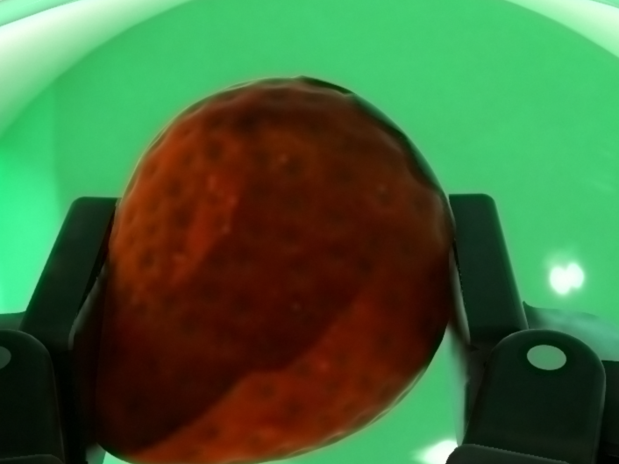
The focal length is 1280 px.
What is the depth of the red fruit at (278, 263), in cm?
15.2
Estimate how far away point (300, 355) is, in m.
0.145
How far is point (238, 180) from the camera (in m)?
0.149
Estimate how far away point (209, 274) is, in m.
0.146
